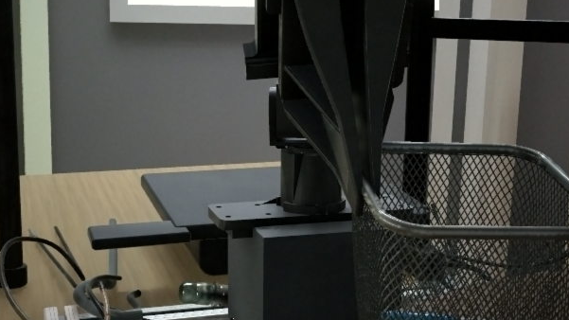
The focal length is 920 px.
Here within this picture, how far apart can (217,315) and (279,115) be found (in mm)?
307

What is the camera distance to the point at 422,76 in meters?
1.374

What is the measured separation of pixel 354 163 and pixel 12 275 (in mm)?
930

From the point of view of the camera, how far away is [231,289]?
97.7 centimetres

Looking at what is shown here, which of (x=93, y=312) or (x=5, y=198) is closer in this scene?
(x=93, y=312)

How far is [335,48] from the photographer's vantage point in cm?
38.8

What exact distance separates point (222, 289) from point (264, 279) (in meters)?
0.156

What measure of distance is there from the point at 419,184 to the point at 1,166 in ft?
2.008

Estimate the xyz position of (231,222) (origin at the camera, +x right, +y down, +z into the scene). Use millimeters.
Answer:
(-50, 59, 871)

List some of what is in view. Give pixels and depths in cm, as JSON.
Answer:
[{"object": "mesh pen holder", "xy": [563, 180], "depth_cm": 41.4}]

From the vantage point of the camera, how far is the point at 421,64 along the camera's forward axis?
137.1 centimetres

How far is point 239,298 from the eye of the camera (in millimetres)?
946

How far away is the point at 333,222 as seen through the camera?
0.899 meters

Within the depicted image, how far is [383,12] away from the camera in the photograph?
38.8 centimetres

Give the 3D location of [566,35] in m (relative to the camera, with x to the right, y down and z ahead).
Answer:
(0.389, -0.172, 1.270)

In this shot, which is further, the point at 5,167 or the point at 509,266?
the point at 5,167

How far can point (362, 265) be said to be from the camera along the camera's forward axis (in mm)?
421

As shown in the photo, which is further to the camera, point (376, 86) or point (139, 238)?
point (139, 238)
